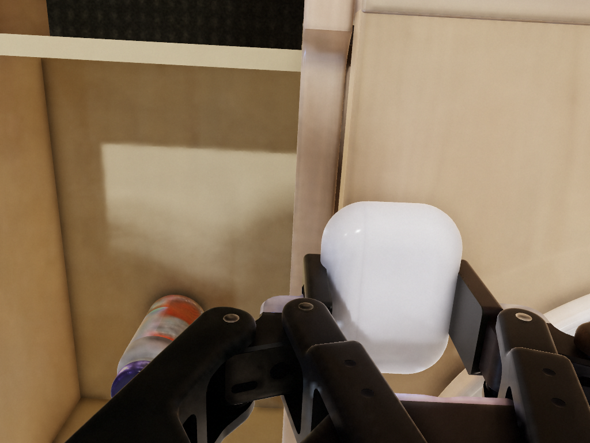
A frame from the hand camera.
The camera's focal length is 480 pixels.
<question>How much farther from the camera is the point at (262, 3) than the point at (222, 186)?</question>
<answer>459 millimetres.</answer>
<question>ok so the point at (180, 79) and the point at (358, 293), which one is further away from the camera in this shot</question>
<answer>The point at (180, 79).</answer>
<question>depth of the point at (157, 288)</question>
<answer>412 millimetres.</answer>
<question>the depth at the point at (216, 414)?</question>
<answer>118 millimetres.</answer>
<question>Say the depth of the point at (400, 225).</question>
<answer>145 millimetres.</answer>
